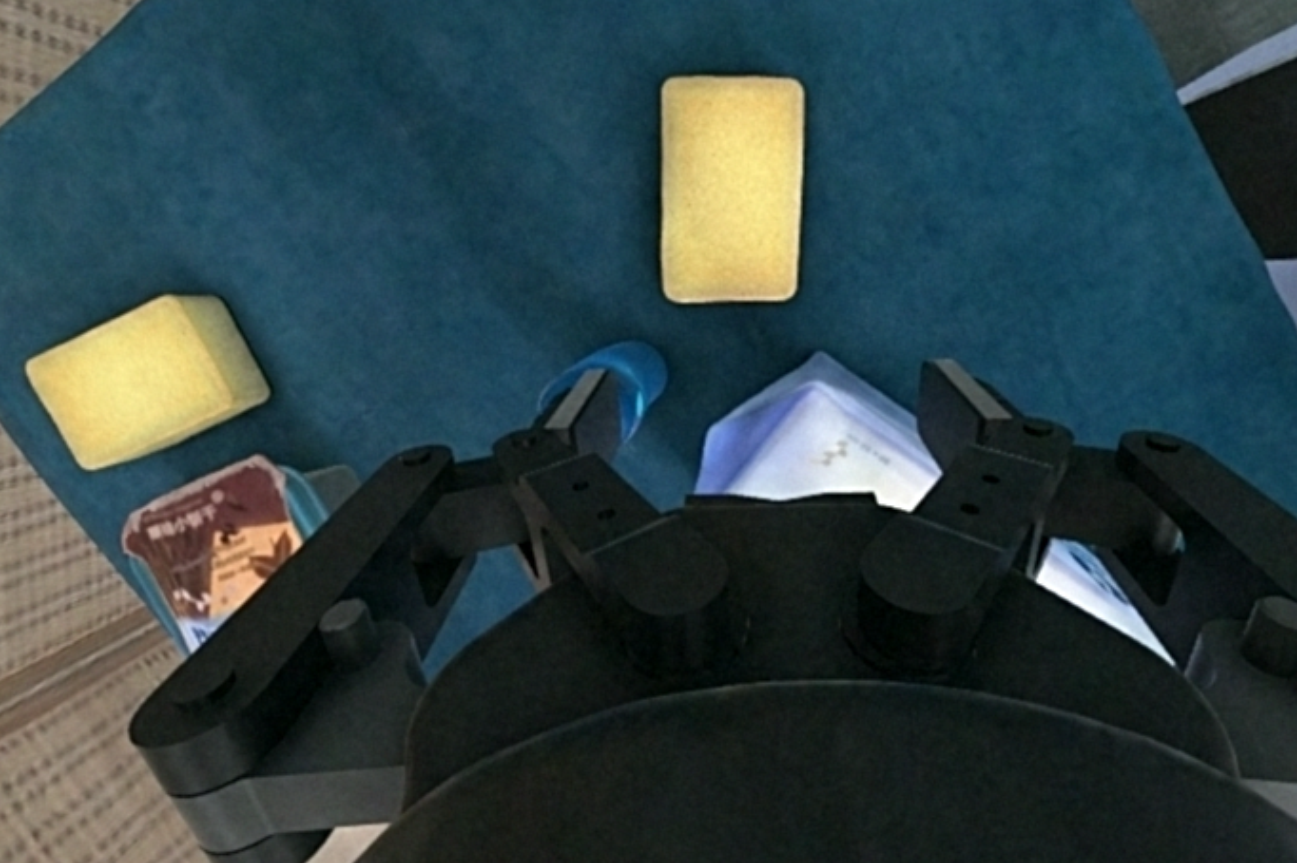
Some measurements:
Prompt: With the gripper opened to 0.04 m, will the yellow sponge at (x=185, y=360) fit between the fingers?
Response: nope

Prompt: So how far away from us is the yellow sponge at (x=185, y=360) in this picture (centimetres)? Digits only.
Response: 30.9

